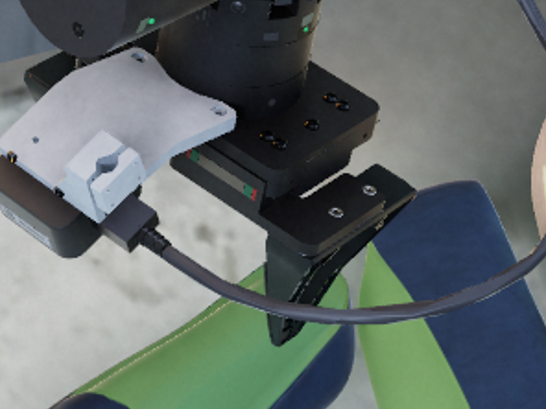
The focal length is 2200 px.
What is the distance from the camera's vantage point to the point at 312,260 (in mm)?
796

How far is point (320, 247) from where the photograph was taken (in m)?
0.80

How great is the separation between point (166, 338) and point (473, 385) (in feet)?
0.45

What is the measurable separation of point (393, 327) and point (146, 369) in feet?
0.41

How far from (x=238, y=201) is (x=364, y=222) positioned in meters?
0.05

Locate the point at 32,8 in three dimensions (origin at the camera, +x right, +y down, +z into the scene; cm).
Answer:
(-8.1, -6.6, 73.5)

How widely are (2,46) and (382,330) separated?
0.798 ft

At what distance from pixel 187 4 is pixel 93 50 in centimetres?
3.5

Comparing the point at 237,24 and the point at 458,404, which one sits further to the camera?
the point at 458,404

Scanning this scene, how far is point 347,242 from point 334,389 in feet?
0.57

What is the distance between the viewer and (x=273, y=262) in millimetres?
813

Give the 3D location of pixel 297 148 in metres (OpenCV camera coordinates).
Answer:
(0.009, -0.020, 0.802)

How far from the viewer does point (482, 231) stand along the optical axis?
101.1 centimetres

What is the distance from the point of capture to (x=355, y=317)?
74.1 centimetres

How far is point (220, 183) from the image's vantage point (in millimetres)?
807

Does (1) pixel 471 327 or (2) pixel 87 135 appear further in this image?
(1) pixel 471 327

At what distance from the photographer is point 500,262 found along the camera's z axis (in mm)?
1002

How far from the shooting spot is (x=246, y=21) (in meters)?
0.78

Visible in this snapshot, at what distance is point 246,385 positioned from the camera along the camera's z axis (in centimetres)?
95.8

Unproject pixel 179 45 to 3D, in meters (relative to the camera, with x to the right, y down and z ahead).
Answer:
(-0.034, -0.058, 0.799)
